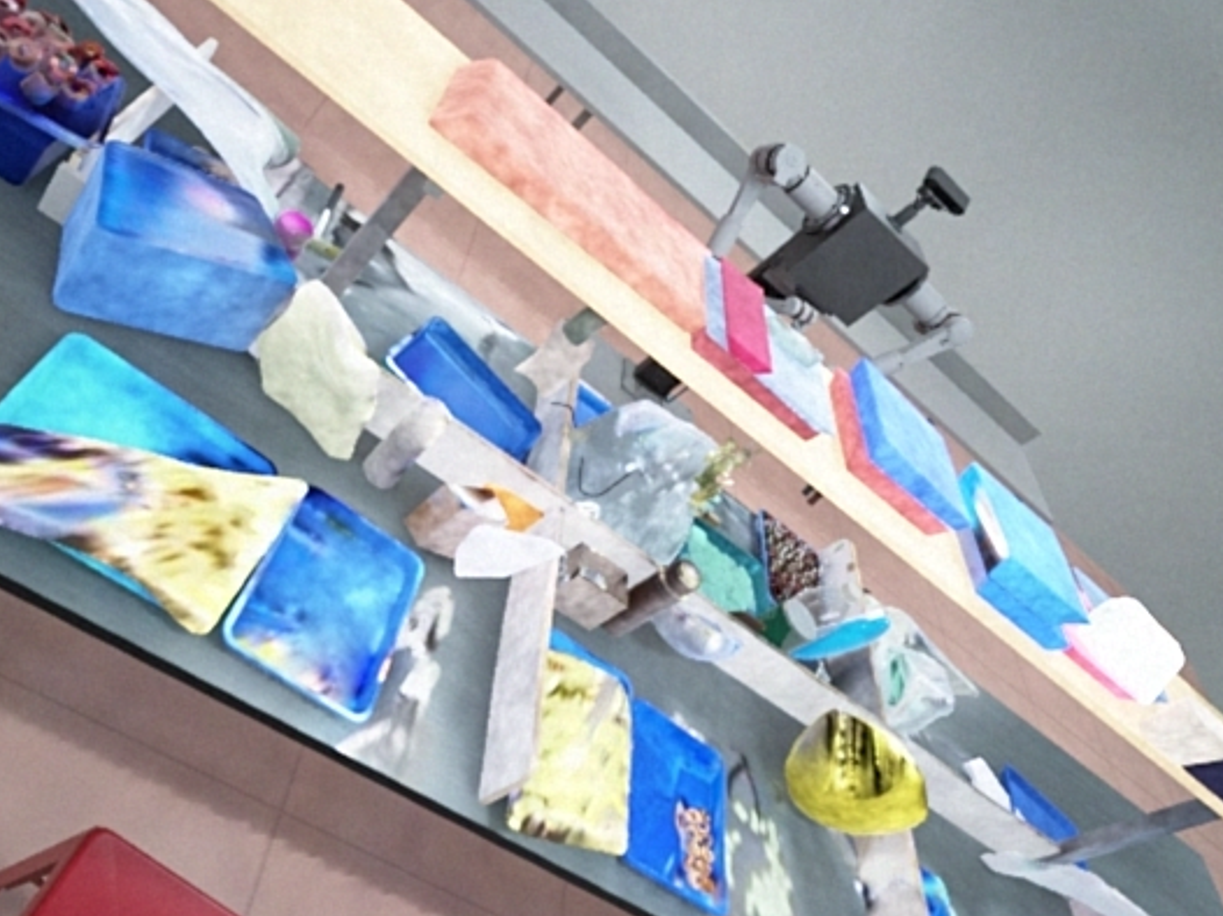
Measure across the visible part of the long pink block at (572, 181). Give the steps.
Actual size ≈ 48.5 cm
Edge pixels: (448, 81), (704, 288)
Size in the image = √((704 - 448)² + (288 - 81)²) = 329 px
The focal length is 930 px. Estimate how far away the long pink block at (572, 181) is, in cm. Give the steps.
Distance from the camera = focal length · actual size / size in the image = 930 · 48.5 / 329 = 137.1 cm
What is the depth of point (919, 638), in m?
2.440
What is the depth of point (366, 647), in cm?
143.5
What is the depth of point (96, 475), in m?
1.241
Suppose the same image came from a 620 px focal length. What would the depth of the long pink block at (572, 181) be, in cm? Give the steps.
Distance from the camera = focal length · actual size / size in the image = 620 · 48.5 / 329 = 91.4 cm
